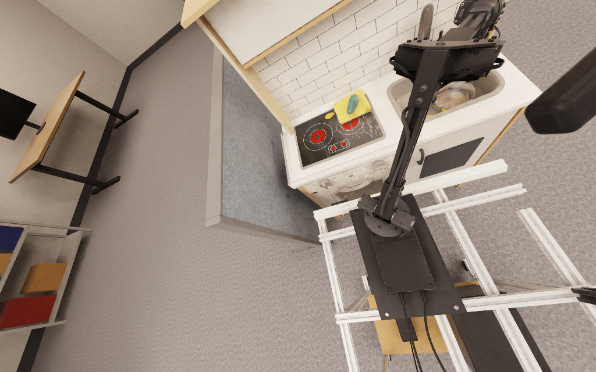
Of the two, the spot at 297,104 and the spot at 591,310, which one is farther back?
the spot at 297,104
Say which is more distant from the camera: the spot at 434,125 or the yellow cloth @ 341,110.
the yellow cloth @ 341,110
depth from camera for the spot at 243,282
1.322 m
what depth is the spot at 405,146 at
0.277 m
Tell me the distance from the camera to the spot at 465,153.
0.651 m
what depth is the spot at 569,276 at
0.348 m
